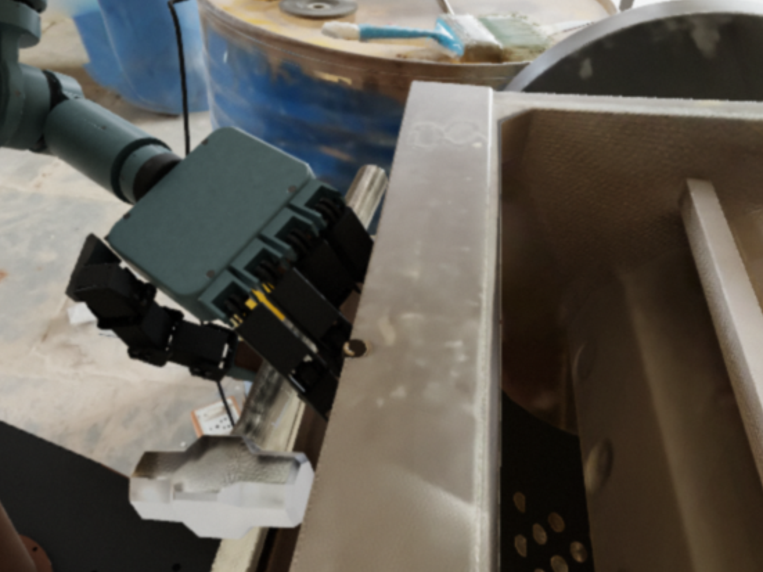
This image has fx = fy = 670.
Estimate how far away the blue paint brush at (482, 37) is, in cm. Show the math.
Physical span ≈ 23.8 cm
Edge pixels: (358, 40), (550, 36)
Span in pixels = √((550 − 358)² + (40 − 36)²) = 192 px
Distance = focal length × physical span ÷ span in pixels = 670 × 23.8 ÷ 192 = 83.1 cm
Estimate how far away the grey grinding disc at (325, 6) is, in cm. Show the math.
Physical span ≈ 10.4 cm
Edge pixels: (278, 6), (358, 6)
Span in pixels = 358 − 278 = 80 px
Distance = focal length × physical span ÷ span in pixels = 670 × 10.4 ÷ 80 = 87.1 cm
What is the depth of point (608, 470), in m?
0.51
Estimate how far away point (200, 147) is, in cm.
42.6
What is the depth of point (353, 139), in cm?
81.2
